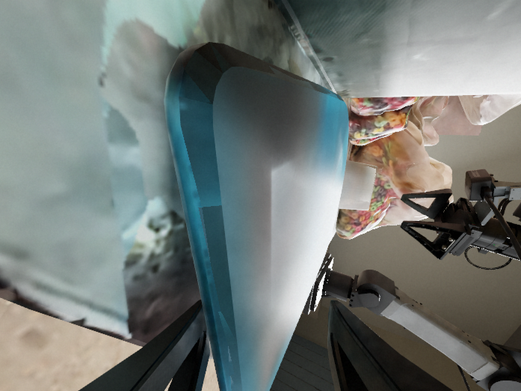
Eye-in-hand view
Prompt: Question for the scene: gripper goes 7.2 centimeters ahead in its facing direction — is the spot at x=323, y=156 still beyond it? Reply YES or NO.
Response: NO

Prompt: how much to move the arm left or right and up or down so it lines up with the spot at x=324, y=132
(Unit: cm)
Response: Centering the claw on the spot at x=324, y=132 means moving it 2.9 centimeters right and 7.3 centimeters up.

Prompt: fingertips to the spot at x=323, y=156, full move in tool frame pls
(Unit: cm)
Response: The fingertips will meet the spot at x=323, y=156 after a gripper-frame move of 3.2 centimeters right, 6.1 centimeters up and 5.3 centimeters forward.

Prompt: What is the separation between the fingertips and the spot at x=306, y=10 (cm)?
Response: The Euclidean distance from the gripper fingertips to the spot at x=306, y=10 is 16.6 centimeters.

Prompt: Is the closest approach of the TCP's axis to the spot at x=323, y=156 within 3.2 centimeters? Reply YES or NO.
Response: NO

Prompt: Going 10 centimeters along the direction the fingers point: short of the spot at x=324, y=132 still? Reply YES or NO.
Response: NO

